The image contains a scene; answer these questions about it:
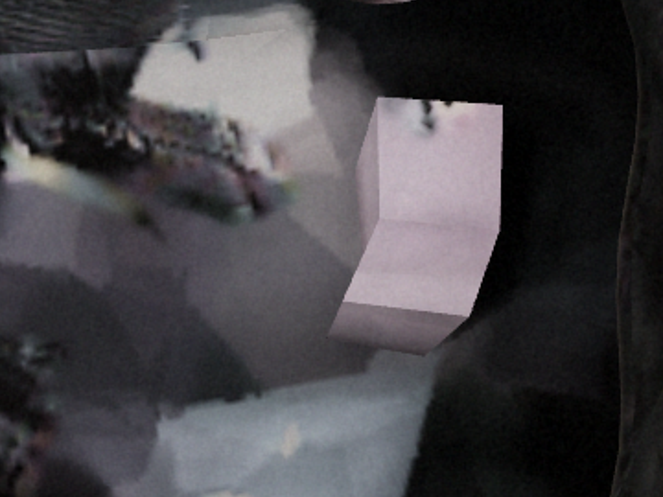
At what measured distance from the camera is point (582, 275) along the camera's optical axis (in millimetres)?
245

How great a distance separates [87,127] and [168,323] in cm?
3.7

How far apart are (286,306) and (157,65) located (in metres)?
0.048

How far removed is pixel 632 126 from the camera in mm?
247

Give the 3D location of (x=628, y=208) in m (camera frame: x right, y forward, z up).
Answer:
(0.034, 0.162, 0.004)

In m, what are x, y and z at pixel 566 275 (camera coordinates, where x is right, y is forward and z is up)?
(0.040, 0.245, -0.005)

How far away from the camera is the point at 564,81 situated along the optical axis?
24.8 cm

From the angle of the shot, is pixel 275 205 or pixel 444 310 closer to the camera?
pixel 444 310

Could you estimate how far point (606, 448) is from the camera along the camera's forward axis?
0.240 m

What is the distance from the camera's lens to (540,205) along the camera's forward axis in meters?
0.247

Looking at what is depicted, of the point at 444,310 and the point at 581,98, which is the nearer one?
the point at 444,310

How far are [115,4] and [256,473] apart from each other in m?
0.081

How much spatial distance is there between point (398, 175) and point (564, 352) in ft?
0.178

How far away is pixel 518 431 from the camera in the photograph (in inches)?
9.43

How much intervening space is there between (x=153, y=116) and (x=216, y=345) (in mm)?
42

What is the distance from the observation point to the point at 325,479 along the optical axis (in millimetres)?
237

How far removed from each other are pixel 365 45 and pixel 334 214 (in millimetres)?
30

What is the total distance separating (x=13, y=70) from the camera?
0.797ft

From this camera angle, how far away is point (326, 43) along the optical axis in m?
0.247

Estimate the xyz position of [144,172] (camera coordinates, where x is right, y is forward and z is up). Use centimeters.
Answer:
(-3.3, 24.4, 1.3)
